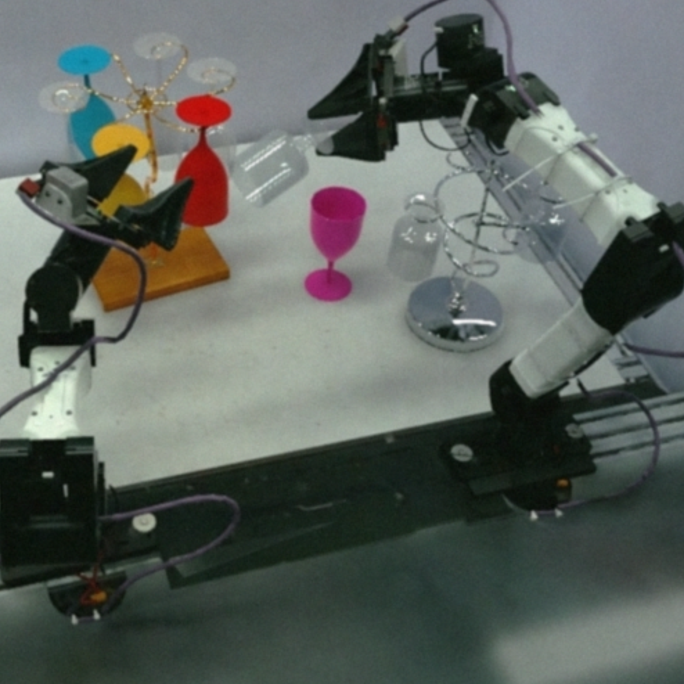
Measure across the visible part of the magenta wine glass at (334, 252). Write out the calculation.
Real size ≈ 18.3 cm
Edges: (331, 301), (339, 187)
Size in the image = √((339 − 331)² + (301 − 187)²) = 114 px
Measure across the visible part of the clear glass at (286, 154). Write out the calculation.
Real size ≈ 12.8 cm
Edges: (238, 189), (325, 127)
Size in the image = √((325 − 238)² + (189 − 127)²) = 107 px
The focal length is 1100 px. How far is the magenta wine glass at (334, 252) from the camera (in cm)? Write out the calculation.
Depth = focal length × real size ÷ size in the image = 1100 × 18.3 ÷ 114 = 176.6 cm
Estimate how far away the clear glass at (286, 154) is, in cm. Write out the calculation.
Depth = focal length × real size ÷ size in the image = 1100 × 12.8 ÷ 107 = 131.6 cm
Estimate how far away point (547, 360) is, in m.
1.341
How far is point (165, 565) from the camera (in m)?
1.290
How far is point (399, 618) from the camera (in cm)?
133.3
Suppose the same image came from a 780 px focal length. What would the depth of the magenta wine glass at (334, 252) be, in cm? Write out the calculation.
Depth = focal length × real size ÷ size in the image = 780 × 18.3 ÷ 114 = 125.2 cm
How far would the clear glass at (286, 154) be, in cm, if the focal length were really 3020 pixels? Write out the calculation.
Depth = focal length × real size ÷ size in the image = 3020 × 12.8 ÷ 107 = 361.3 cm
